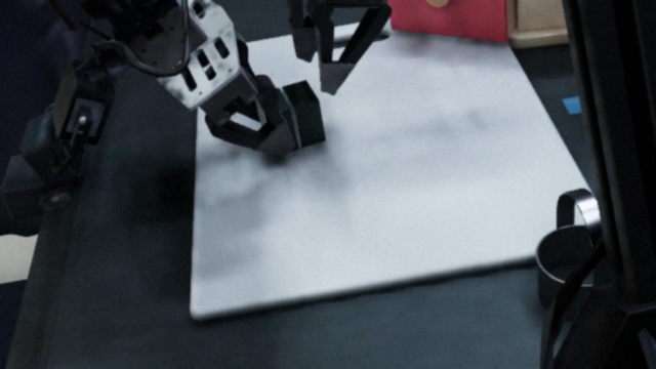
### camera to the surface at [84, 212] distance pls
70.4 centimeters

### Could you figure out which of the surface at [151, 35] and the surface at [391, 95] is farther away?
the surface at [391, 95]

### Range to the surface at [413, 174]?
66.7 centimeters

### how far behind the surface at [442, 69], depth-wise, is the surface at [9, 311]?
100.5 centimeters

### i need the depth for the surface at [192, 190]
70.7 centimeters

